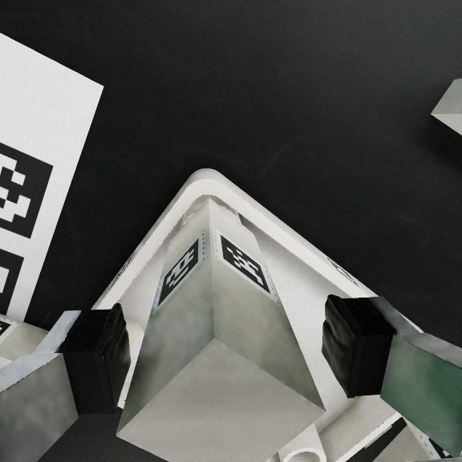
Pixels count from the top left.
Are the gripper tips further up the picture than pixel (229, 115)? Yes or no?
no
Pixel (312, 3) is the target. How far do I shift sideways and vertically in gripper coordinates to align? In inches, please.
right by 1.9 in / up by 4.2 in
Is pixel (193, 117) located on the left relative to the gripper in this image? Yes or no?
yes
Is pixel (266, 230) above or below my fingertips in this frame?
above
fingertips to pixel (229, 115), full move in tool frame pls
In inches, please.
right by 0.3 in / up by 2.1 in / forward by 4.1 in
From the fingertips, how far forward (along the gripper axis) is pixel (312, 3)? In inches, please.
4.1 in
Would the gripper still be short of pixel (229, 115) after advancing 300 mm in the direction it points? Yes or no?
no
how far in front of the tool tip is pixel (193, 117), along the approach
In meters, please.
0.105 m
